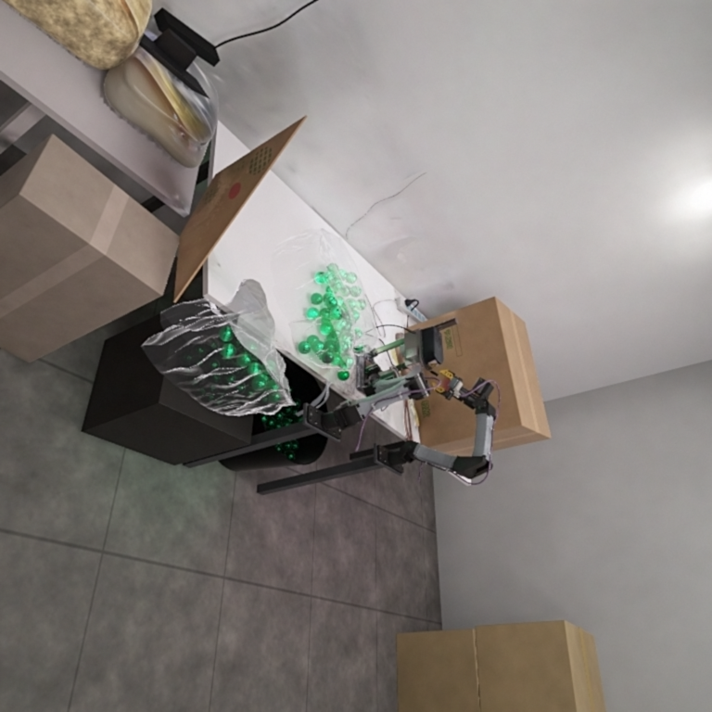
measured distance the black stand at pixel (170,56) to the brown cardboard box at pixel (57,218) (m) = 0.68
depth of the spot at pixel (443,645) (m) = 3.30
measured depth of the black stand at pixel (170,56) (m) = 1.83
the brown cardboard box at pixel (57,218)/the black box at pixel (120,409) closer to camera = brown cardboard box
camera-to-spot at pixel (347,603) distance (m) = 3.20
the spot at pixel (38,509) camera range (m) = 1.98
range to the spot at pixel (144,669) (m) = 2.13
